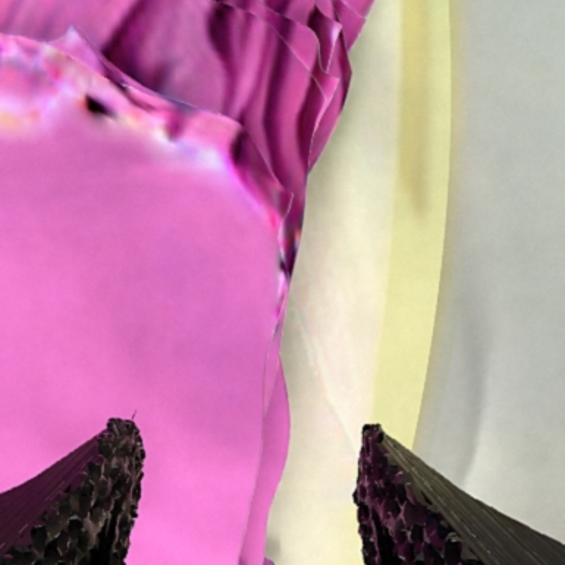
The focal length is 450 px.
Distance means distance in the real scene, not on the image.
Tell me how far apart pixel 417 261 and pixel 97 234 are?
90 millimetres

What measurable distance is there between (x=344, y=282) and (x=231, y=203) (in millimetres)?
53

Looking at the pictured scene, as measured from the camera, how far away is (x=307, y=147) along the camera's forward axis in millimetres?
106

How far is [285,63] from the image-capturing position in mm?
93

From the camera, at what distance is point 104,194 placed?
0.087 m

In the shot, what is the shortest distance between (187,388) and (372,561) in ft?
0.195

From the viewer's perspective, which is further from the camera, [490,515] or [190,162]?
[190,162]

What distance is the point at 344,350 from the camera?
0.467ft

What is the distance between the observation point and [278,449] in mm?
125

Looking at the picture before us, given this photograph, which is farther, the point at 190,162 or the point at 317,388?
the point at 317,388

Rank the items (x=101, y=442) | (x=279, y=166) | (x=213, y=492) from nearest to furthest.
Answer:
(x=101, y=442) → (x=279, y=166) → (x=213, y=492)

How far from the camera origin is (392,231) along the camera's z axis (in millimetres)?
129

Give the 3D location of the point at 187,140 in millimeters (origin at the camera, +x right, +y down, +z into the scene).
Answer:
(-19, -29, 87)

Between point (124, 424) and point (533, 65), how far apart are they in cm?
14.4

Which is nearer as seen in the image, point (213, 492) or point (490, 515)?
point (490, 515)

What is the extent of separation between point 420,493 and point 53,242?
8.7cm

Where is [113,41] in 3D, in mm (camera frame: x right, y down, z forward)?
(-35, -51, 81)

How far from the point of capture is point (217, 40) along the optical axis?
0.275 ft

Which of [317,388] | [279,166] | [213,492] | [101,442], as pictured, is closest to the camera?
[101,442]

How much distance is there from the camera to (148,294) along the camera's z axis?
0.097m

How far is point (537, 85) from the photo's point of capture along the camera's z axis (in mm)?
110

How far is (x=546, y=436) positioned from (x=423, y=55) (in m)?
0.145

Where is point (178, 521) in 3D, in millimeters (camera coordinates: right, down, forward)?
(-33, 77, 128)
